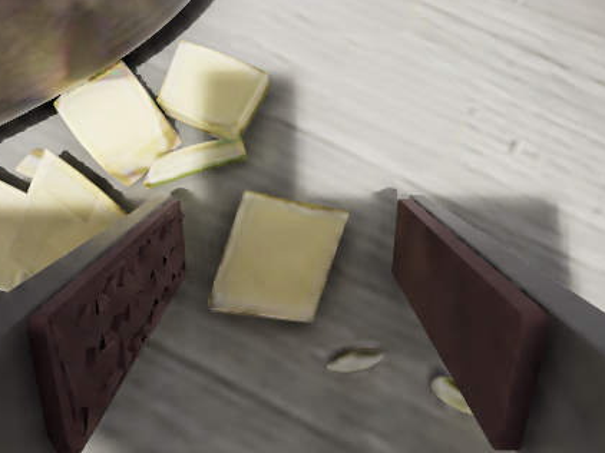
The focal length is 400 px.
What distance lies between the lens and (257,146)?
11.9 centimetres

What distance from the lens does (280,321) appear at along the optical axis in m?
0.10

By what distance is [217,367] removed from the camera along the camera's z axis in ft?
0.33

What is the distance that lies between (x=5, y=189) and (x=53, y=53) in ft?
0.12

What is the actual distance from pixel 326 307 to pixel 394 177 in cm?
4.3

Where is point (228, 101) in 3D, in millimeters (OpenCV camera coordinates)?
(-21, -35, 113)

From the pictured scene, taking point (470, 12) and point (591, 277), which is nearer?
point (591, 277)

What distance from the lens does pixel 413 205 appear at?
87 mm

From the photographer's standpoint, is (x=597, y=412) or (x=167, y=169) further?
(x=167, y=169)

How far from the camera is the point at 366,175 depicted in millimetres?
117

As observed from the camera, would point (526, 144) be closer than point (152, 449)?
No

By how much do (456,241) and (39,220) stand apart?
0.10 m

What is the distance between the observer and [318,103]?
0.404 ft

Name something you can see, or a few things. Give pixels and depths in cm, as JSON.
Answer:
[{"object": "yellow cheese slice", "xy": [261, 268], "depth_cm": 10.1}]

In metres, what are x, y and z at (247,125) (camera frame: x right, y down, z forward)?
(-0.017, -0.030, 0.118)

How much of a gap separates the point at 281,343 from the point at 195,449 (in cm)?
3.3

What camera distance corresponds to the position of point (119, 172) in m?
0.11

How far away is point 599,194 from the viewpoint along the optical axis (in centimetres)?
11.7
